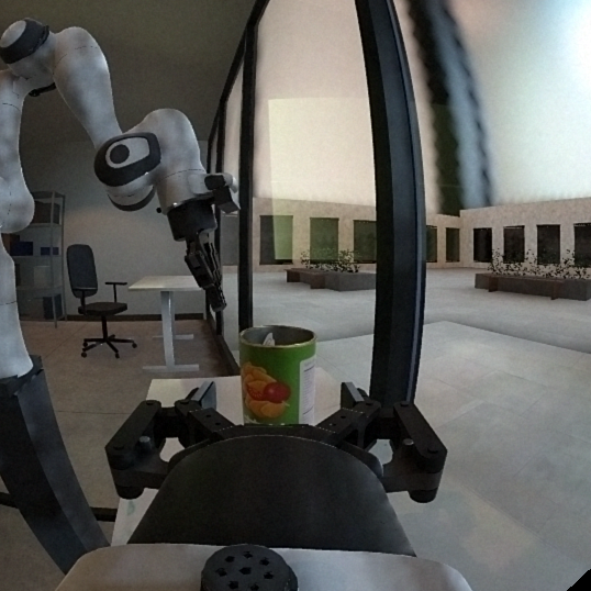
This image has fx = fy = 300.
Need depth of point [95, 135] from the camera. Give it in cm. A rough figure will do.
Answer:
Somewhere near 42 cm.
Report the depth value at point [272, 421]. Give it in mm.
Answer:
The camera is 236 mm from point [272, 421].
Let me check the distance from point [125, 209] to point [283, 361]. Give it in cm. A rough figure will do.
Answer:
Straight line: 45 cm.
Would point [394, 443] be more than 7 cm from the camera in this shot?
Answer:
yes
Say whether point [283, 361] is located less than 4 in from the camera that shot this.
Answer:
no
